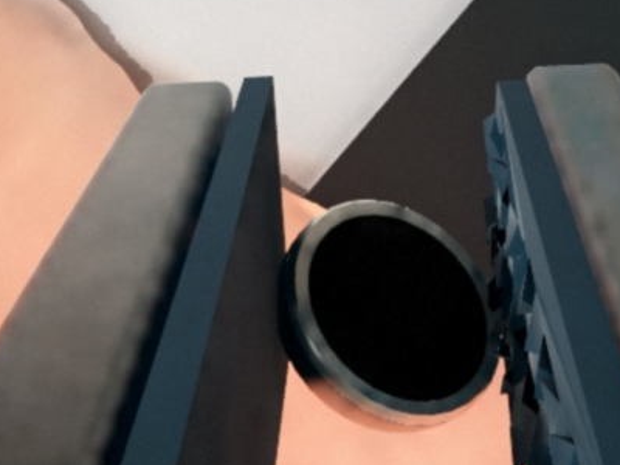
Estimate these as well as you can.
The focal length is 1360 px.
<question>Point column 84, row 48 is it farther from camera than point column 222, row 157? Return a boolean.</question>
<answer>True</answer>
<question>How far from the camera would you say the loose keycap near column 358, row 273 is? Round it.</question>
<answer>4 inches.</answer>
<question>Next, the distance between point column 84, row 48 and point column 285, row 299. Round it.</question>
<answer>4 inches.</answer>
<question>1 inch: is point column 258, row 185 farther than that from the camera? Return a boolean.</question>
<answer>True</answer>
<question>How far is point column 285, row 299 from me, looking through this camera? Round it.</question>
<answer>3 inches.</answer>
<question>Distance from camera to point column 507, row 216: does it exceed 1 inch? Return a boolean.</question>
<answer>True</answer>
